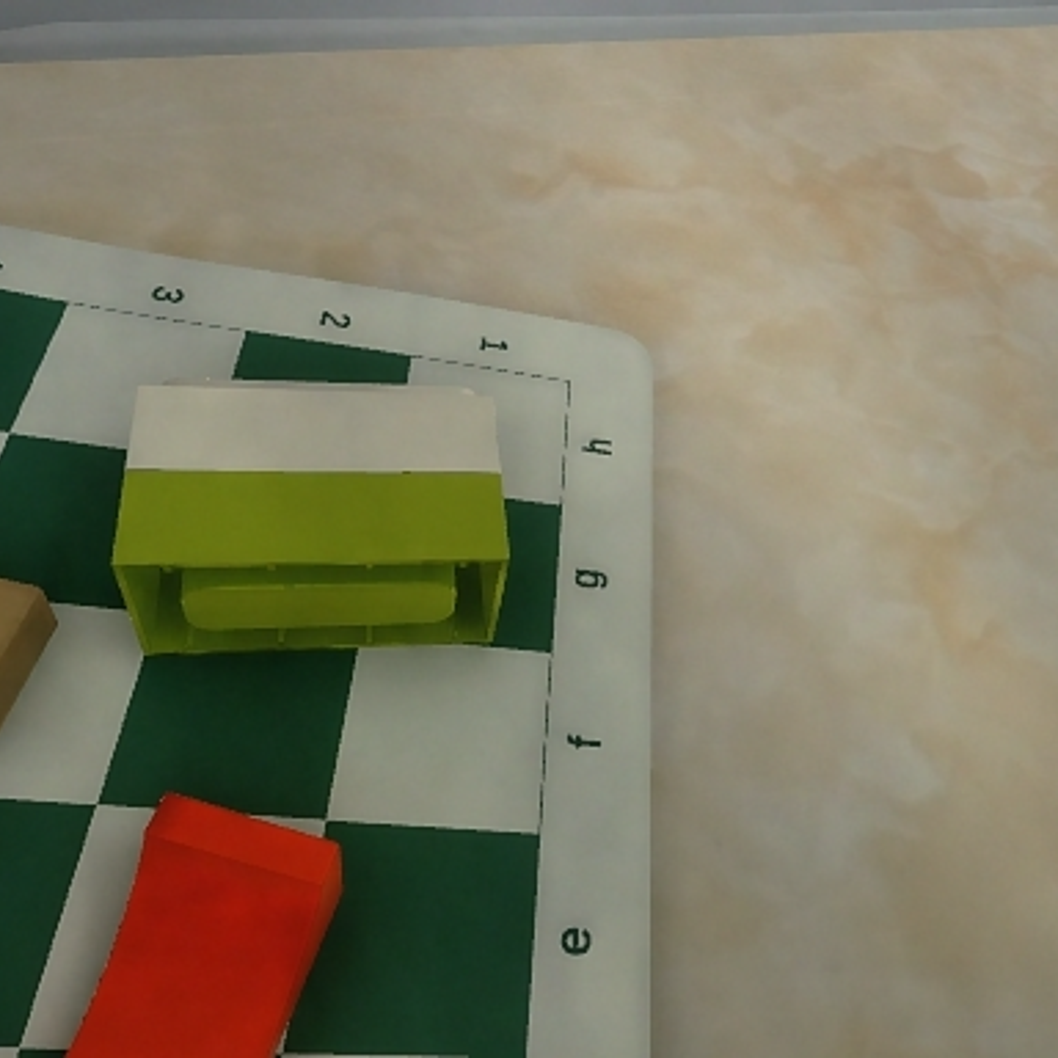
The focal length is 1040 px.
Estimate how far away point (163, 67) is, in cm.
28.8
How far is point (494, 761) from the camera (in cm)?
19.7
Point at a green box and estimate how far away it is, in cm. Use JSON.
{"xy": [329, 577], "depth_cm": 18.5}
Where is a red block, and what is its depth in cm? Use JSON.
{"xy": [172, 960], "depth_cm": 15.6}
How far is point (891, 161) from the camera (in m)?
0.35
